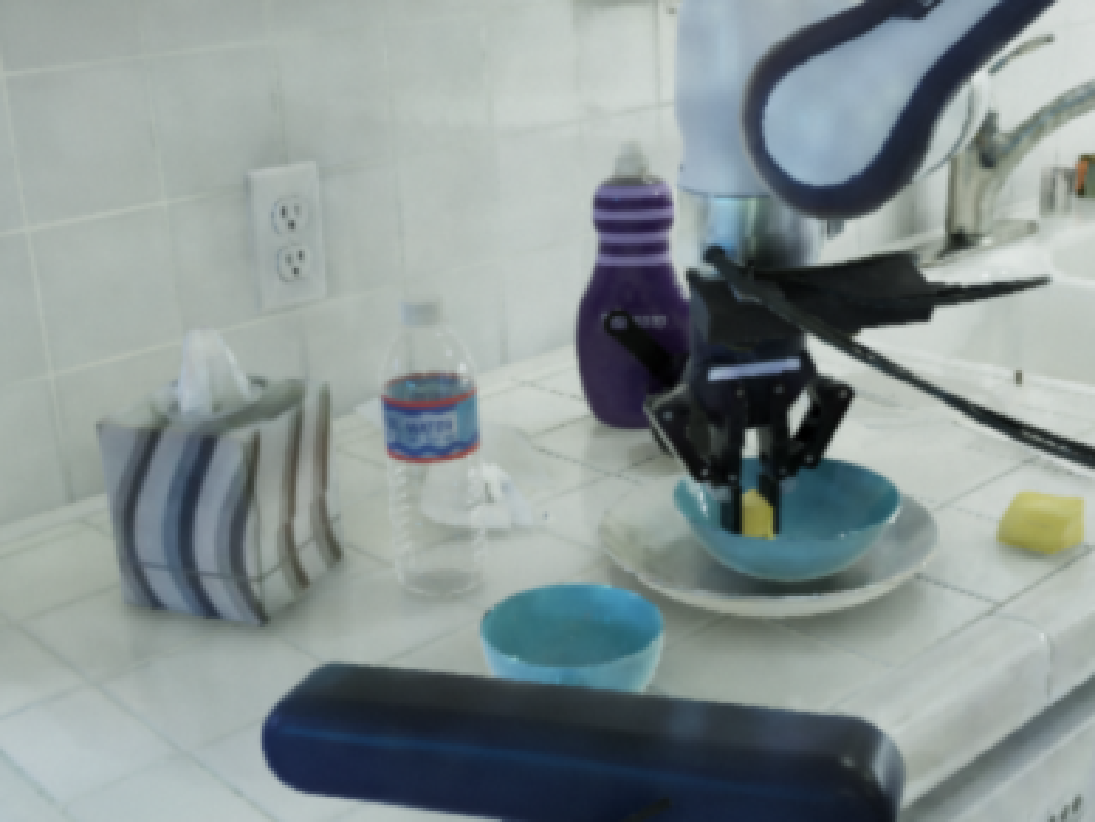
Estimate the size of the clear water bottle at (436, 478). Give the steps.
Real span ≈ 17.7 cm
Endpoints: (423, 324), (446, 593)
Span in pixels = √((446 − 423)² + (593 − 324)²) = 270 px
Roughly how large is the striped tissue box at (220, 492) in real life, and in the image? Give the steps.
Real span ≈ 19.2 cm
Endpoints: (204, 325), (234, 621)
Span in pixels = √((234 − 204)² + (621 − 325)²) = 298 px
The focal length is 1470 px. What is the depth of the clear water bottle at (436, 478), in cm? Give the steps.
Depth = focal length × real span ÷ span in pixels = 1470 × 17.7 ÷ 270 = 96.4 cm
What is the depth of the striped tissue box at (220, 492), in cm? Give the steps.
Depth = focal length × real span ÷ span in pixels = 1470 × 19.2 ÷ 298 = 94.7 cm
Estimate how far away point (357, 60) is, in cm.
122.6
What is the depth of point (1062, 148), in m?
1.99
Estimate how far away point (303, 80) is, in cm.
119.6
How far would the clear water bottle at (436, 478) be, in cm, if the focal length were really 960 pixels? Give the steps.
Depth = focal length × real span ÷ span in pixels = 960 × 17.7 ÷ 270 = 62.9 cm
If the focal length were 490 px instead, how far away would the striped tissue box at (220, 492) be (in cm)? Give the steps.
Depth = focal length × real span ÷ span in pixels = 490 × 19.2 ÷ 298 = 31.6 cm
